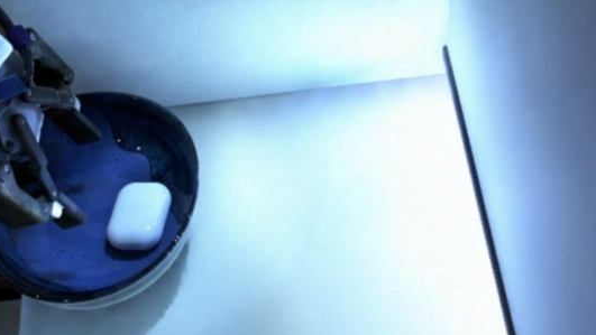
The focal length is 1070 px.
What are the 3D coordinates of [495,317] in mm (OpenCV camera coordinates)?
(147, 111, 803)

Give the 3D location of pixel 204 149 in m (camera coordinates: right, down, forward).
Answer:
(-0.079, -0.015, 0.909)

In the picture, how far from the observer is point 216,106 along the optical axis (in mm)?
932

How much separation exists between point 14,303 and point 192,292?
276mm

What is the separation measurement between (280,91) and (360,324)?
9.04 inches

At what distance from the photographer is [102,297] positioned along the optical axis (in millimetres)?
768

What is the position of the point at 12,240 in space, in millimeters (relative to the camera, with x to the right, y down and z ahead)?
(-226, 58, 850)

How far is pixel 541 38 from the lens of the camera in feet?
1.77

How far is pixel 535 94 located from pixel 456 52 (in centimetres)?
26.6

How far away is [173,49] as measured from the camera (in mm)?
873

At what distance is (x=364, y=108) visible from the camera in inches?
36.10

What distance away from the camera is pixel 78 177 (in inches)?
35.04

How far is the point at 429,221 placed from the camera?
0.85m

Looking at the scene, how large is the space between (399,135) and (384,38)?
0.270 ft

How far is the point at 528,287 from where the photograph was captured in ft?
2.19

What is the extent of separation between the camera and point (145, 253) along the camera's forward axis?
84.0 cm

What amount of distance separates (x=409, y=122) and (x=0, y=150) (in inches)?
14.29

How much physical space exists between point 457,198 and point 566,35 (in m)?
0.38
